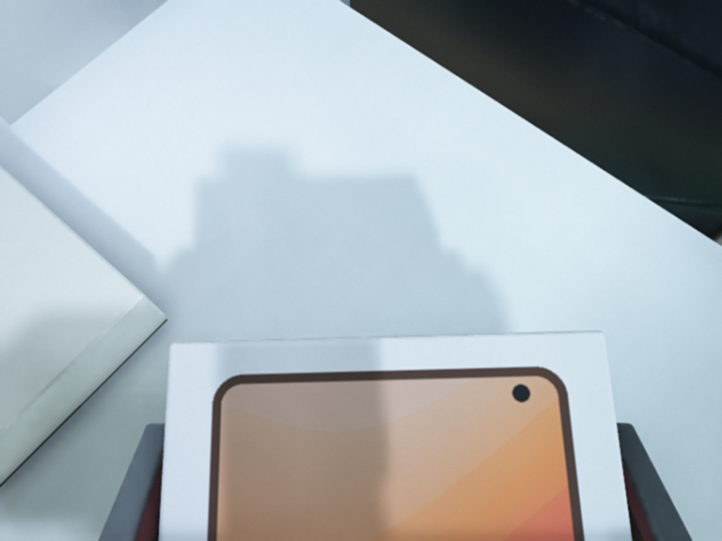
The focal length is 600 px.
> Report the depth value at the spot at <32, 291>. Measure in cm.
From where the picture was taken, the spot at <32, 291> is about 18.5 cm away.
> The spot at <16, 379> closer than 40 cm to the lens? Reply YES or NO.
YES
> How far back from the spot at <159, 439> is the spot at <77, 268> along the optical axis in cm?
The distance from the camera to the spot at <77, 268> exceeds that to the spot at <159, 439> by 7.1 cm.
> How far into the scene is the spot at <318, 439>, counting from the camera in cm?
The distance between the lens and the spot at <318, 439> is 10.6 cm.
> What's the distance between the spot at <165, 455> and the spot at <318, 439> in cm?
The direct distance between the spot at <165, 455> and the spot at <318, 439> works out to 2.7 cm.
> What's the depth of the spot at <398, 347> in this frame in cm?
Measured from the camera, the spot at <398, 347> is 11.0 cm away.
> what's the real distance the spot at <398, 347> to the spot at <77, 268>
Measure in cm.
Going straight from the spot at <398, 347> to the spot at <77, 268> covers 12.5 cm.
